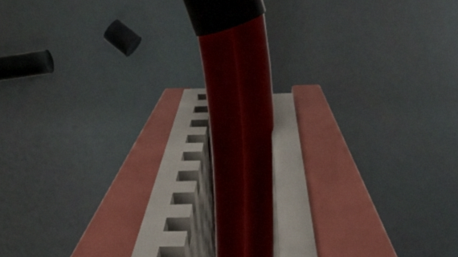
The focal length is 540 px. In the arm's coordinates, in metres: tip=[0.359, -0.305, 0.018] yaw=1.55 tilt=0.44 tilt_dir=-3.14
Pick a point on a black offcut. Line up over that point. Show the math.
Black offcut: at (20, 65)
Where the gripper would land: (250, 143)
Error right in the image ≈ -0.042 m
Error up in the image ≈ 0.016 m
Image right, in the arm's axes = (cos(yaw), sin(yaw)) = (cos(1.55), sin(1.55)) = (0.021, 1.000)
Image up, in the arm's axes = (-sin(yaw), cos(yaw)) = (-1.000, 0.021)
Move = error right × image right + error up × image up = -0.042 × (0.021, 1.000) + 0.016 × (-1.000, 0.021) = (-0.017, -0.042) m
Target = tip + move = (0.359, -0.305) + (-0.017, -0.042) = (0.342, -0.347) m
Length of the move = √((-0.017)² + (-0.042)²) = 0.045 m
Already lined up (within 0.02 m)? 0.045 ≥ 0.02, so no
